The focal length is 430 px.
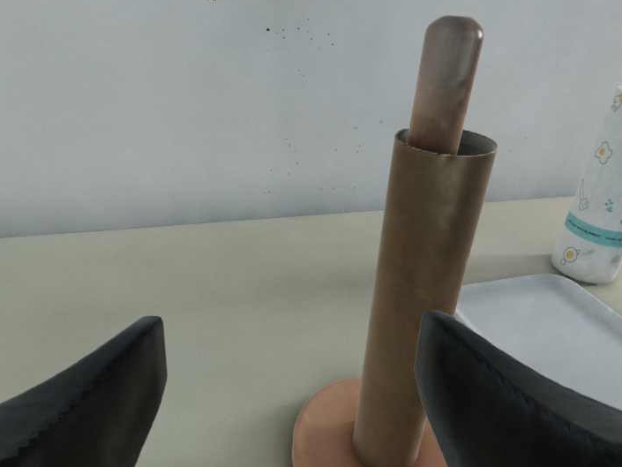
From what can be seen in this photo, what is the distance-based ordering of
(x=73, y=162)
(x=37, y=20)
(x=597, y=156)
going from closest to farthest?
(x=37, y=20) → (x=597, y=156) → (x=73, y=162)

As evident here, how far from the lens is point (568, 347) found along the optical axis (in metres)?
0.47

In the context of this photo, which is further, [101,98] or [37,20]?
[101,98]

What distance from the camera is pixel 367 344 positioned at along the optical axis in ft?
0.94

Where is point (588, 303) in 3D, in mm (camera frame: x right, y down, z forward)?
(342, 86, 539)

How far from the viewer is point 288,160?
66.5cm

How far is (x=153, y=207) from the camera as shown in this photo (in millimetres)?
645

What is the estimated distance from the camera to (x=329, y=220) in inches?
27.96

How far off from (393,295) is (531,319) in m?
0.35

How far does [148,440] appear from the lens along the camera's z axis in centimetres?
35.7

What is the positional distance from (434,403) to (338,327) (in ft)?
1.26

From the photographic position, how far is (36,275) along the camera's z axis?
538 millimetres

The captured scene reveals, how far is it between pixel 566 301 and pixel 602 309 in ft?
0.12

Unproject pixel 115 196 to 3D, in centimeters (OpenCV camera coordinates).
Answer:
(-28.1, -5.3, 62.2)

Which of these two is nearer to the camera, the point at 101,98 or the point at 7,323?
the point at 7,323

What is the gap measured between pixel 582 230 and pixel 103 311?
60.2cm

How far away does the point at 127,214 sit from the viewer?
0.64 m

